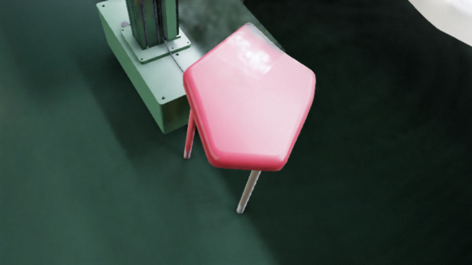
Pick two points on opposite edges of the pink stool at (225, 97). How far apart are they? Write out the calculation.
Physical size: about 30.7 cm
Edge pixels: (190, 66), (289, 154)
Size in the image = sqrt((289 - 190)^2 + (154 - 66)^2) = 132 px
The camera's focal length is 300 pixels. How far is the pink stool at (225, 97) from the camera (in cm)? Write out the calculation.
Distance = focal length * physical size / size in the image = 300 * 30.7 / 132 = 69.8 cm
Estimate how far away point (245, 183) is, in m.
1.104
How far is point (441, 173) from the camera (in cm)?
124.5
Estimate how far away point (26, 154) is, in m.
1.043
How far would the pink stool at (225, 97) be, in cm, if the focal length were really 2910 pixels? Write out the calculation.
Distance = focal length * physical size / size in the image = 2910 * 30.7 / 132 = 676.8 cm
